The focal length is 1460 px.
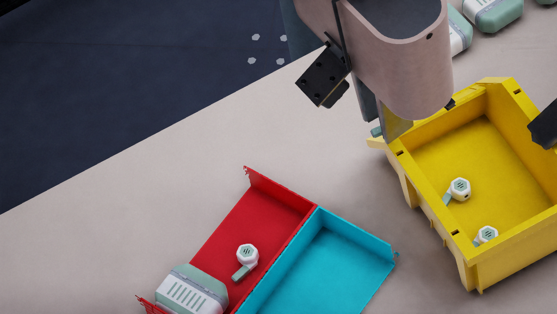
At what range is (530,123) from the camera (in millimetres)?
1125

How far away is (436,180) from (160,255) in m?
0.23

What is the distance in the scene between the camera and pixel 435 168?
120.6 cm

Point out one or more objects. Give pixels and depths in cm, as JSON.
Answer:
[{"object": "earbud", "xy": [245, 251], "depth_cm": 117.4}]

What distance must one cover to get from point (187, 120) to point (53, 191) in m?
0.13

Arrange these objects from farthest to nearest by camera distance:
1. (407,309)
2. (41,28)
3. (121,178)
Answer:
(41,28) > (121,178) > (407,309)

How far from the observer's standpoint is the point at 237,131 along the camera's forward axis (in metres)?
1.26

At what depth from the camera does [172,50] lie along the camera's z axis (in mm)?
2338

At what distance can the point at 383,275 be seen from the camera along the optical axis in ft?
3.81

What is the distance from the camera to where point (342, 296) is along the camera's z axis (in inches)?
45.50

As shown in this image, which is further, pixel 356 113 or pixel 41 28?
pixel 41 28

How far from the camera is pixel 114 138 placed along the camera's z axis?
225.8 cm

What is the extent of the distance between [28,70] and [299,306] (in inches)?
50.93

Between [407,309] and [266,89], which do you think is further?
[266,89]

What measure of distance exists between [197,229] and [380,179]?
15.8 cm

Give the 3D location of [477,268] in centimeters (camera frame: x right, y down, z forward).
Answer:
(15.0, 8.4, 110.4)

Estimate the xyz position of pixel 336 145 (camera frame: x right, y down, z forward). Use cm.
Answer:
(4.9, -1.0, 123.7)

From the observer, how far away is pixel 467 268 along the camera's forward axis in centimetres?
111.2
